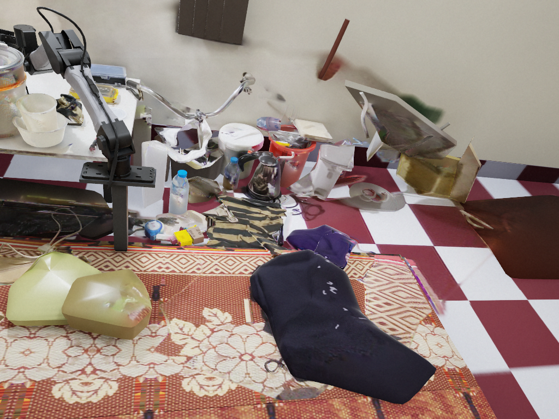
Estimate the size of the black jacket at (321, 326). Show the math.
Real size ≈ 60.7 cm
Endpoints: (262, 264), (393, 403)
Size in the image = √((393 - 262)² + (403 - 264)²) = 191 px
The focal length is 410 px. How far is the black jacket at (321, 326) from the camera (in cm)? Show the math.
Depth = focal length · real size / size in the image = 410 · 60.7 / 191 = 130.3 cm
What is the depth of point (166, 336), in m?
1.215
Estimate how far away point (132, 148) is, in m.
1.195
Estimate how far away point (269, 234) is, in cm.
168.5
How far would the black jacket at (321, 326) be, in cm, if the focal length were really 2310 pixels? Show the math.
Depth = focal length · real size / size in the image = 2310 · 60.7 / 191 = 734.1 cm
